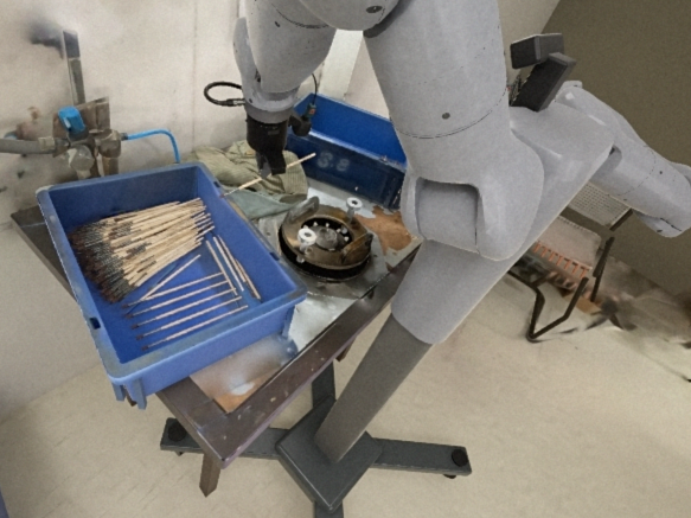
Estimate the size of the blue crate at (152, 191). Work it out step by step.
True size ~ 31.5 cm
Opposite edges: (78, 304), (259, 231)
Apparent size = sqrt((259 - 78)**2 + (304 - 231)**2) = 195 px
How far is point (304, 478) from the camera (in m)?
1.182
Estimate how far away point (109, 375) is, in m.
0.486
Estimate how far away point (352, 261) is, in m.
0.876
